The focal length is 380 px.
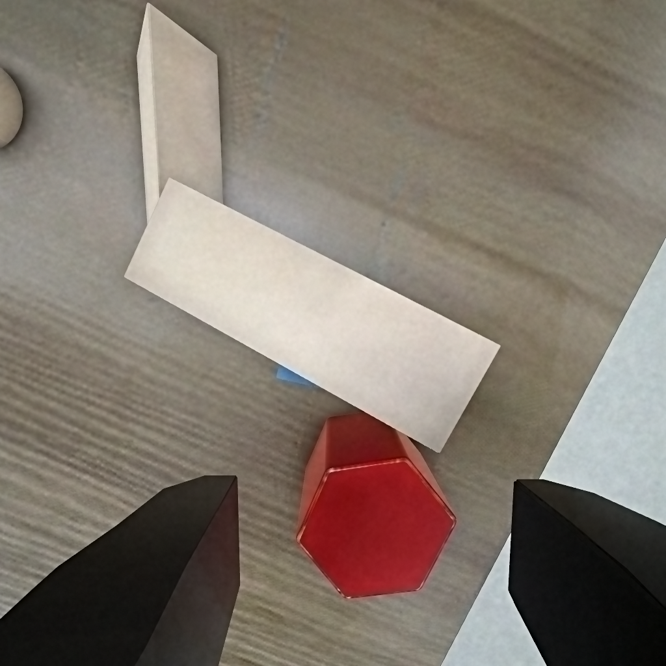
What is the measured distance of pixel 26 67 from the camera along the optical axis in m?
0.124

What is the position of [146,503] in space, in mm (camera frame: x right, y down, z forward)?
(-30, 27, 61)

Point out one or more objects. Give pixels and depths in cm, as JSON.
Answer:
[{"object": "long wooden block", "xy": [213, 278], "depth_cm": 9.6}]

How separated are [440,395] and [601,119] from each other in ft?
0.376

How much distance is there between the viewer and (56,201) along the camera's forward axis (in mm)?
128

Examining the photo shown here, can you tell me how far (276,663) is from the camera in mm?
148

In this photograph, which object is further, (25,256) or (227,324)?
(25,256)

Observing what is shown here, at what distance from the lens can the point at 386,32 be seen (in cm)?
12.3

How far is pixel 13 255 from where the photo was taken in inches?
5.13

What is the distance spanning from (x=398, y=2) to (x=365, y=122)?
38mm

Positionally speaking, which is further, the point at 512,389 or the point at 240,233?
the point at 512,389

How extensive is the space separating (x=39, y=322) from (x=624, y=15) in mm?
222

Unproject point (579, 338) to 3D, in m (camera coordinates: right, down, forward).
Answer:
(0.087, 0.002, 0.135)

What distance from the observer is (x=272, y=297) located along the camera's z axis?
0.093 m

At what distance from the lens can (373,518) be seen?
0.098 m

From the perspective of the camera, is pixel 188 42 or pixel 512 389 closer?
pixel 188 42

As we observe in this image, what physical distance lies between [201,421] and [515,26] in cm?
17.0

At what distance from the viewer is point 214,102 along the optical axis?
4.85 inches
